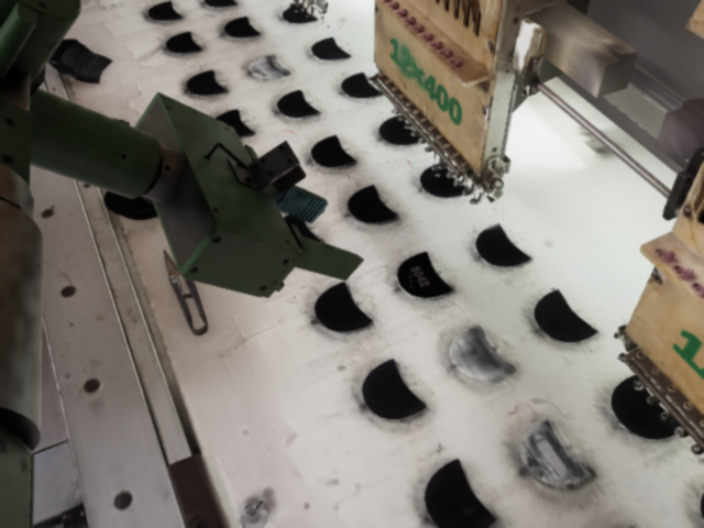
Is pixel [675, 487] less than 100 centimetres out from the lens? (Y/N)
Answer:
Y
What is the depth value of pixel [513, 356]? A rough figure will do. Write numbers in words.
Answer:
Fifty-eight centimetres
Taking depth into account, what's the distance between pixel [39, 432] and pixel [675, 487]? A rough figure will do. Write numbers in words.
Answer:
Forty-four centimetres
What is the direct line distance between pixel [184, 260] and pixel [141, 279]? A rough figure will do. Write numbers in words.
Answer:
Twenty-four centimetres
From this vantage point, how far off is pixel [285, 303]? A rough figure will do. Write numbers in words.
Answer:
Sixty-two centimetres
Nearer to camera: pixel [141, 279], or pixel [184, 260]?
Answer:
Pixel [184, 260]
